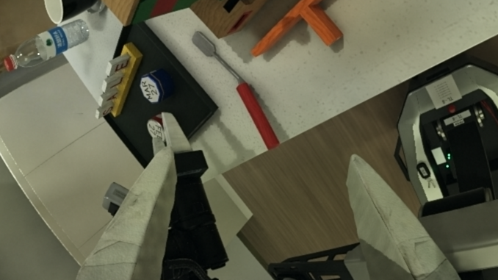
the point at (488, 266) left or right of hand - right
fingertips → the point at (221, 92) - 33.1 centimetres
the point at (473, 209) L-R distance from jaws - right 33.1 centimetres
fingertips to the point at (473, 209) along approach axis - 10.8 centimetres
